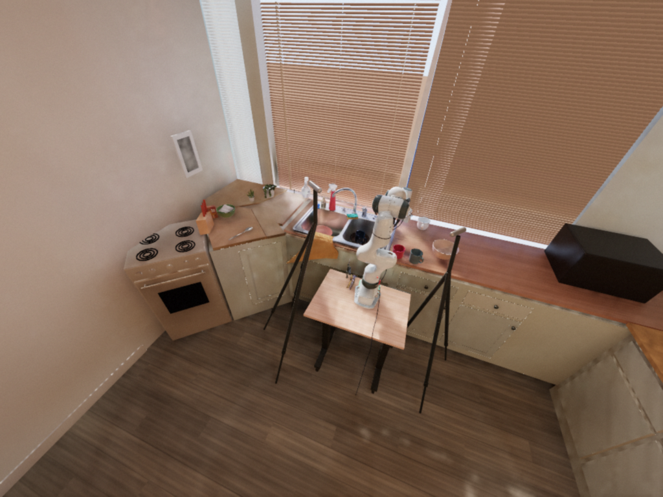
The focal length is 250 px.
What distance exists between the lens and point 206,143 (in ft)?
7.456

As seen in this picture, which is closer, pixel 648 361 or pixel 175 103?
pixel 648 361

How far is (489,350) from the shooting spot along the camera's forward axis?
2.051 meters

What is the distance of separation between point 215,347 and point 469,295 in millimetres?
2162

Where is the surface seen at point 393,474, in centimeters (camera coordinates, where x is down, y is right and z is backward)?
(147.8, 40.9, -164.0)

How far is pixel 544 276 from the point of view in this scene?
1.827 m

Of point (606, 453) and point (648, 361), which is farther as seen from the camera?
point (606, 453)

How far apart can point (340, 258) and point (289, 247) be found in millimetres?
470

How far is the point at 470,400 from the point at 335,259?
1554 mm

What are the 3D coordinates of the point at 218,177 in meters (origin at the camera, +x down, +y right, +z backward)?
(-0.712, -1.135, -2.514)

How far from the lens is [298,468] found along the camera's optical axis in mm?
1641

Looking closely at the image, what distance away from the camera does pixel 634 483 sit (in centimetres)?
130.9

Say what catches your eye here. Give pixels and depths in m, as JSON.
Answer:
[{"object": "corner cabinet door", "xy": [257, 274], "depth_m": 2.241}, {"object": "drawer", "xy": [485, 300], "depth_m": 1.783}]

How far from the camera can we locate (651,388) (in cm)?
134.4

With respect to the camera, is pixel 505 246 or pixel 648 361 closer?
pixel 648 361

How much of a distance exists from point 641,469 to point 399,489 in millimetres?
1269

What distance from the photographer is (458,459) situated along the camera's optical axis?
1709 mm

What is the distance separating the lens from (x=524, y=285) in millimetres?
1748
